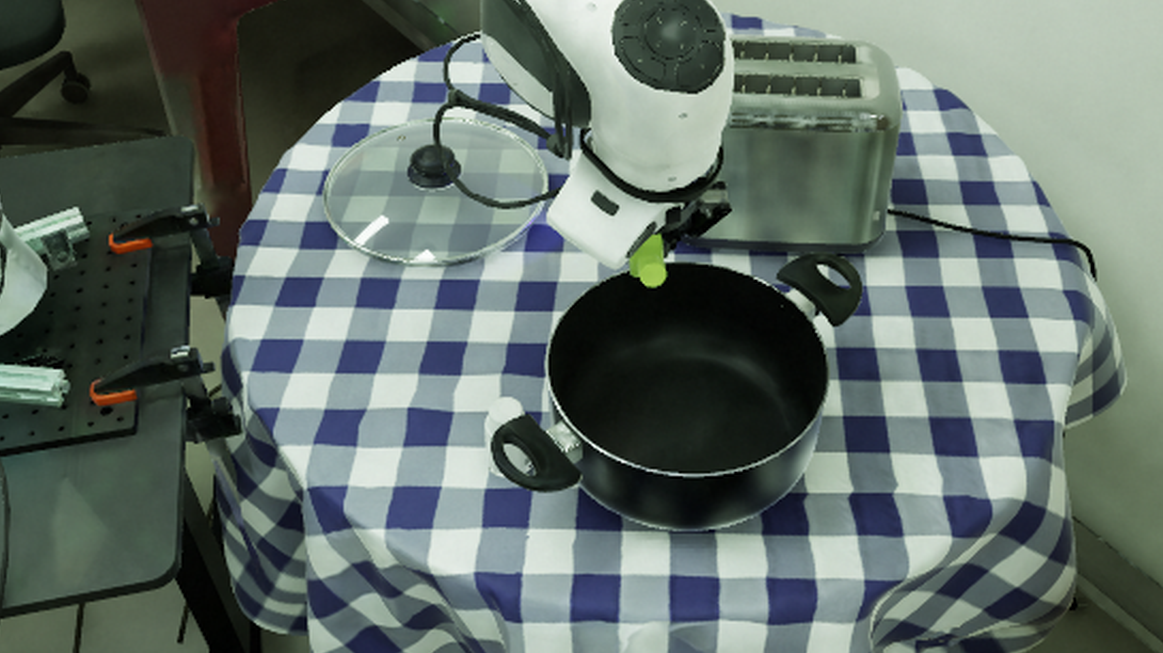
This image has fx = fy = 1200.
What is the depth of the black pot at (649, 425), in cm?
107.6
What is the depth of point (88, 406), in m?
1.105
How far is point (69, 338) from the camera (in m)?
1.164
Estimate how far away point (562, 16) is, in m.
0.729
